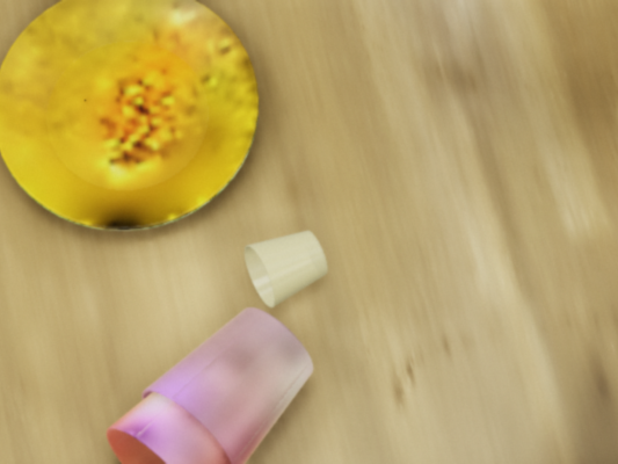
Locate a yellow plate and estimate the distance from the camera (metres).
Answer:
(80, 136), 1.781 metres

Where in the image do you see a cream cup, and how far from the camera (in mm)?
(283,256), 1715 mm

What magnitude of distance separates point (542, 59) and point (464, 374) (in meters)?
0.220

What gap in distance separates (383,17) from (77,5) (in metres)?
0.199

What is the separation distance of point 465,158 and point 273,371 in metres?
0.209

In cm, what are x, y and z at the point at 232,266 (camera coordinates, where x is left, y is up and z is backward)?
(4.8, -2.2, -175.4)

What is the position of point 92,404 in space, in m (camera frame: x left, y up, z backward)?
(0.134, -0.107, -1.723)

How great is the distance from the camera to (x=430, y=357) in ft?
5.676

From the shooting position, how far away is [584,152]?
177.7 cm

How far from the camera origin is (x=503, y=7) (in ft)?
5.952

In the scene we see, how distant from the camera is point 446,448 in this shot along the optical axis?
1.709m

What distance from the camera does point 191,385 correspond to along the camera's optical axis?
1.652 m

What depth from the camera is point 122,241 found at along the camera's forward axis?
1761 millimetres

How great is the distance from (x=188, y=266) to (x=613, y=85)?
11.76 inches

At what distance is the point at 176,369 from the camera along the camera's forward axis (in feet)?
5.475

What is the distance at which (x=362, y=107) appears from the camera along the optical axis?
179.1cm
